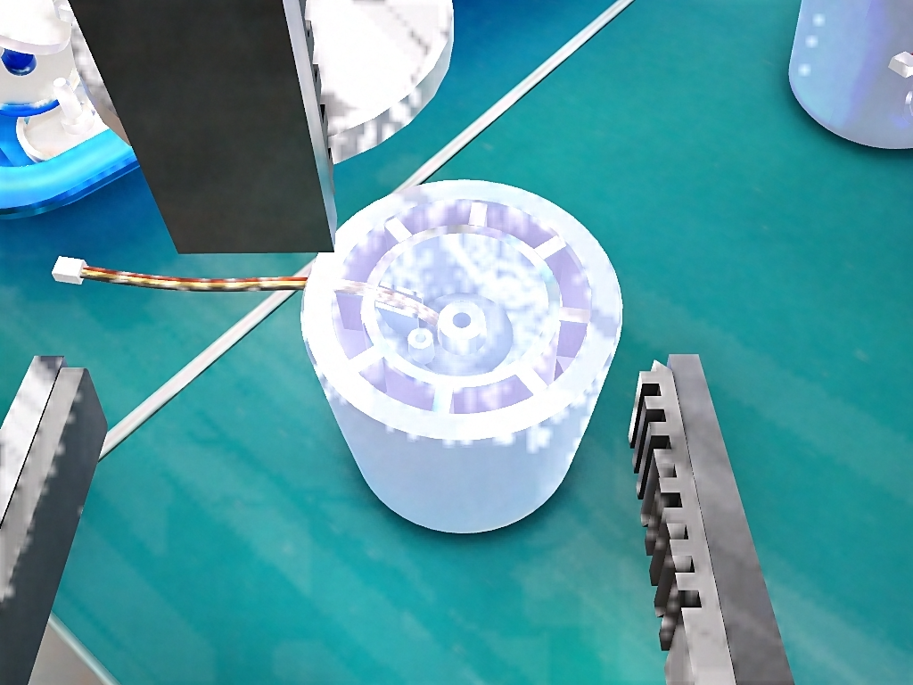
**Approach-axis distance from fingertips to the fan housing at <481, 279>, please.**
~0.068 meters

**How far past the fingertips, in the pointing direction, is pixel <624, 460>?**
~0.060 meters

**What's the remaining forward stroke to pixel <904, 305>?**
~0.100 meters

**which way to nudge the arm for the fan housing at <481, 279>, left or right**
right

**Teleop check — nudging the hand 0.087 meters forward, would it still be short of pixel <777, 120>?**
yes

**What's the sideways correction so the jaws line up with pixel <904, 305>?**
right by 0.121 meters

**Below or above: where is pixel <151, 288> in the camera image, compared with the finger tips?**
above

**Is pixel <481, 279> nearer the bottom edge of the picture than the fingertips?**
no

